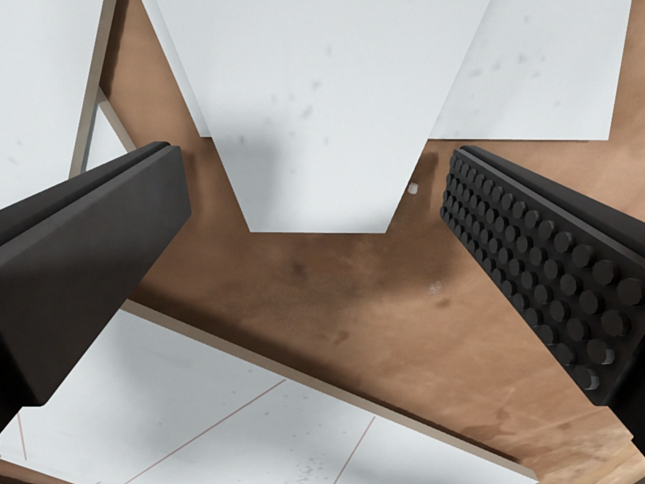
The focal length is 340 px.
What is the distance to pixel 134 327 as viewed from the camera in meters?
0.13

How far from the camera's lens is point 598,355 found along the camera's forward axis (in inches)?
1.77

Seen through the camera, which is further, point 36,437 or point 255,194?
point 36,437

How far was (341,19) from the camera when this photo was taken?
0.08m

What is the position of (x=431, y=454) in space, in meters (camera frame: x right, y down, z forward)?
(0.055, 0.107, 0.174)

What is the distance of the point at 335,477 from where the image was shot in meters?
0.18

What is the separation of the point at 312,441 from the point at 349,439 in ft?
0.06

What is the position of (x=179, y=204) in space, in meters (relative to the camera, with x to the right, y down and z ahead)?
(-0.038, -0.010, 0.089)

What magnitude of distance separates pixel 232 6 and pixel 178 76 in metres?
0.03

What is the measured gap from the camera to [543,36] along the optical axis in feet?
0.30

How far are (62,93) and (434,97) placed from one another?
0.10 meters

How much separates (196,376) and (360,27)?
139 millimetres

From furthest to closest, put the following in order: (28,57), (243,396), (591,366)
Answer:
(243,396) → (28,57) → (591,366)

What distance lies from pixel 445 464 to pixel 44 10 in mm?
237

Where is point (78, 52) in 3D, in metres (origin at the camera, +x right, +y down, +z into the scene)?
(-0.061, -0.047, 0.083)

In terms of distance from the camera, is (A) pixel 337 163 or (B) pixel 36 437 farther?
(B) pixel 36 437

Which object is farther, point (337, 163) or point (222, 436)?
point (222, 436)

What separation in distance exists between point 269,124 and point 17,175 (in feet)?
0.24

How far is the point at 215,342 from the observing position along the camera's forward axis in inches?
5.39

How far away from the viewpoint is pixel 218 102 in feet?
0.30

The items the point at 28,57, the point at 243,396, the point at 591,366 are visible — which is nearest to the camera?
the point at 591,366

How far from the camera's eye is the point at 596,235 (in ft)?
0.15

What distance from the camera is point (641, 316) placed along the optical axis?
4.0 centimetres
